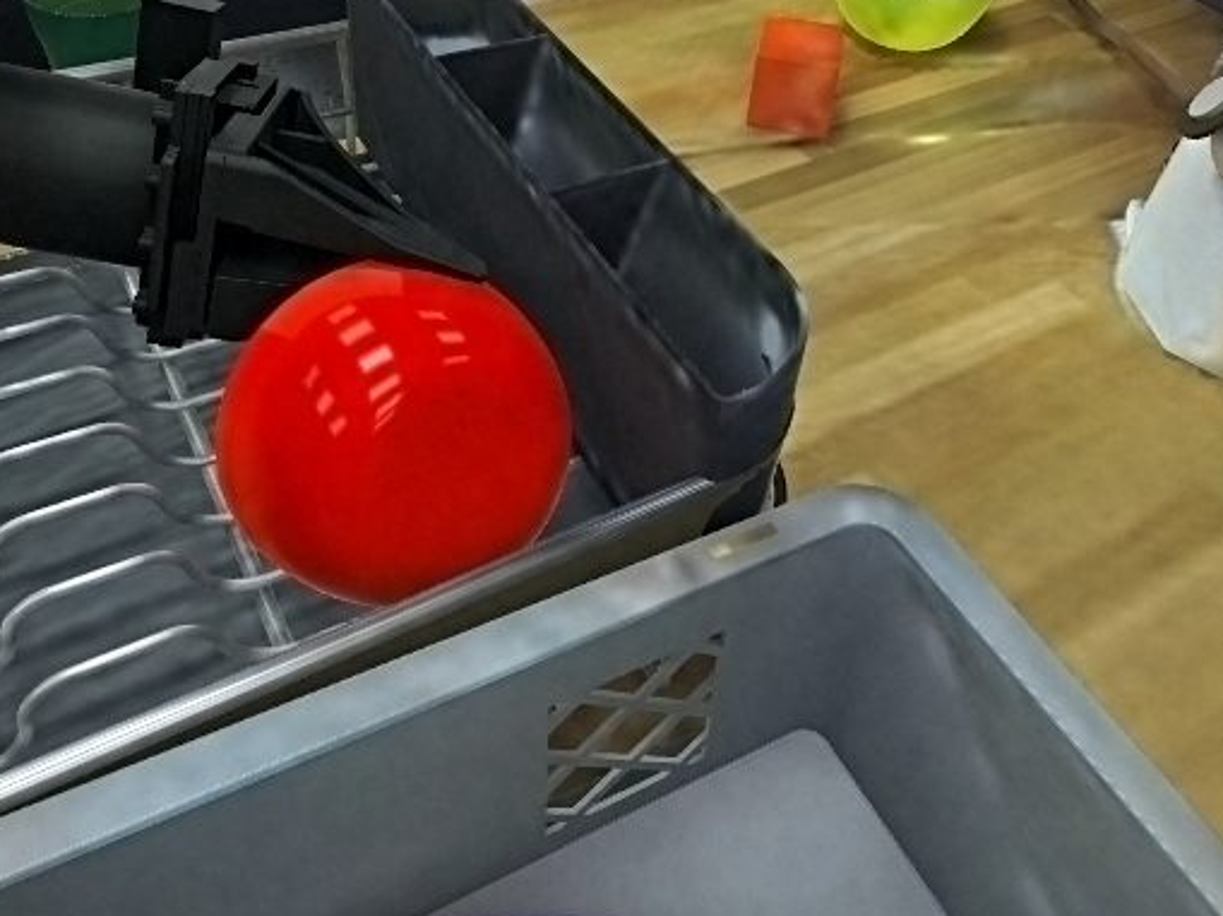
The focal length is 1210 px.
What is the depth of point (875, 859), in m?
0.40
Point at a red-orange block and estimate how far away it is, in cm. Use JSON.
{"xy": [810, 51], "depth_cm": 71.1}
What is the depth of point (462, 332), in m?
0.35
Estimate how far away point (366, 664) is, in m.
0.32
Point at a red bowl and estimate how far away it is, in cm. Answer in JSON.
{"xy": [469, 443], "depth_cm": 34.8}
